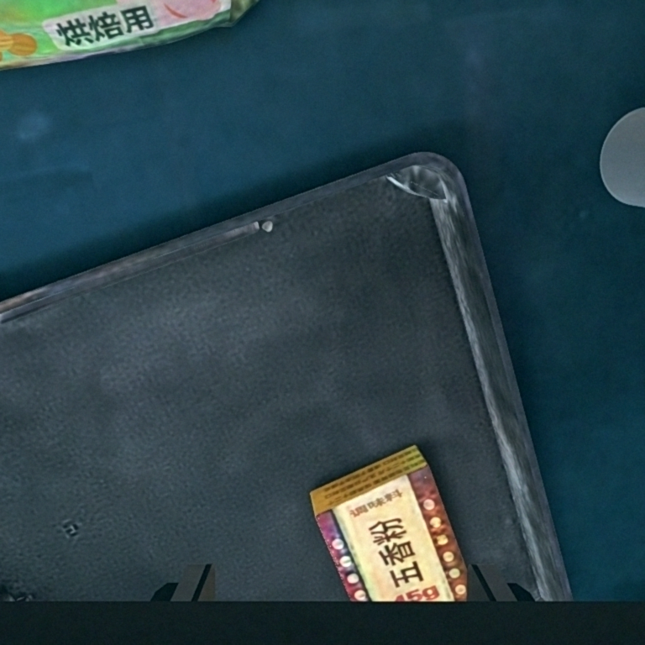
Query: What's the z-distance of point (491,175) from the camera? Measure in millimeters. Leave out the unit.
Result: 277
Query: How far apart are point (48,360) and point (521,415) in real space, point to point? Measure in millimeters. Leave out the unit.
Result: 208
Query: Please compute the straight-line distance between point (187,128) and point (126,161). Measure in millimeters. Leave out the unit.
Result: 29
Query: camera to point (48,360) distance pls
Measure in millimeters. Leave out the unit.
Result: 265
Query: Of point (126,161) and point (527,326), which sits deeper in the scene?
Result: point (527,326)
